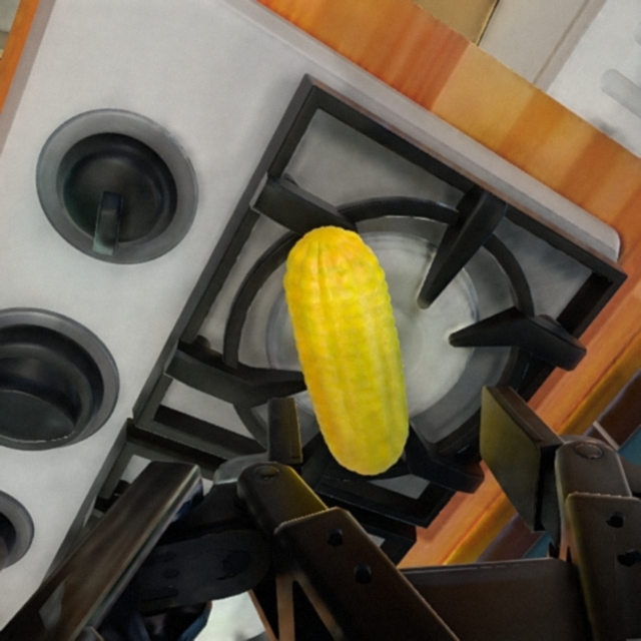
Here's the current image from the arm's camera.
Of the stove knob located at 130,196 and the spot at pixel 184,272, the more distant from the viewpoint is the spot at pixel 184,272.
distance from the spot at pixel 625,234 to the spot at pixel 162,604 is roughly 8.6 in
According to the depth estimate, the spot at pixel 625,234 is 9.6 in from the camera.
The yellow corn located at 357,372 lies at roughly 7.0 in from the camera.
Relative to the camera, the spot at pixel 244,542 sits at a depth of 4.5 in.
